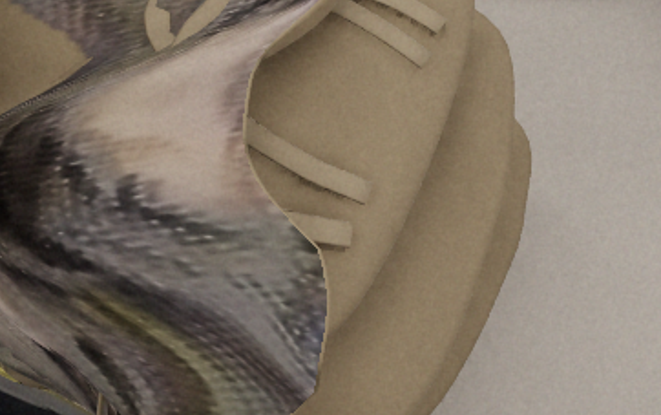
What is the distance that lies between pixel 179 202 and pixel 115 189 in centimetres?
3.3

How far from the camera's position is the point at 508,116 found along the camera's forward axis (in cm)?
66.6

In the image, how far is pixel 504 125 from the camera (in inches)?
25.96

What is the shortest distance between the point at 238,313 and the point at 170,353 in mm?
47

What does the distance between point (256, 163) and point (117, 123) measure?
0.087m

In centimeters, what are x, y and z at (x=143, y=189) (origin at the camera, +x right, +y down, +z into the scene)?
(-9.3, -1.0, 46.1)

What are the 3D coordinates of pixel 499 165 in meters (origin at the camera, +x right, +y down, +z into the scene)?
(0.128, -0.031, 0.642)

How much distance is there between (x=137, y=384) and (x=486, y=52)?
365 millimetres

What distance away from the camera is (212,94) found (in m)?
0.478

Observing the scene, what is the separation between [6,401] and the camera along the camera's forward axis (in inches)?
42.60

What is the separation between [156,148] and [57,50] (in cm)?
13.2

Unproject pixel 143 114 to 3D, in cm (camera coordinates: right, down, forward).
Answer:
(-9.8, -5.1, 47.9)

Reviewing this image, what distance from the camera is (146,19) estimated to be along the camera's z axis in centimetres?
55.2

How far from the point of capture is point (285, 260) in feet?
1.489

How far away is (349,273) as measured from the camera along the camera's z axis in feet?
1.702

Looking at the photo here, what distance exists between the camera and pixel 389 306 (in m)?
0.584

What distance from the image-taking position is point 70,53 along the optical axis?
55.2 centimetres
